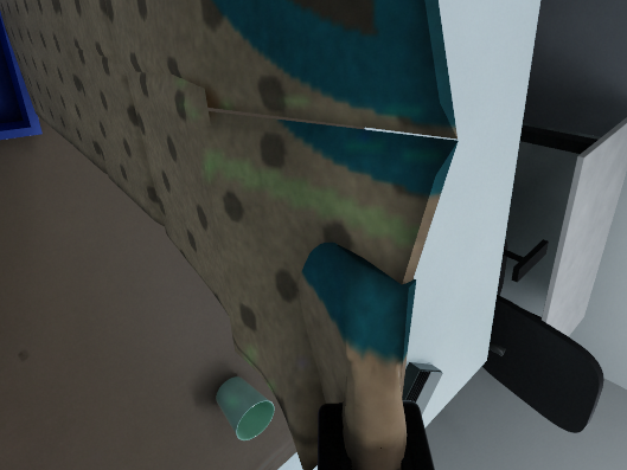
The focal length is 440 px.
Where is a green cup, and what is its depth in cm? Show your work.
Pixel: (238, 398)
Edge pixels: (220, 386), (264, 429)
Size in pixels = √((264 - 220)² + (429 - 386)²) = 62 px
Actual size ≈ 10.7 cm
Distance = focal length · actual size / size in pixels = 440 · 10.7 / 62 = 75.9 cm
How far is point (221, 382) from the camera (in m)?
0.772
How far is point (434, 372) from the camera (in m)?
1.297
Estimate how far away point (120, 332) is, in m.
0.605
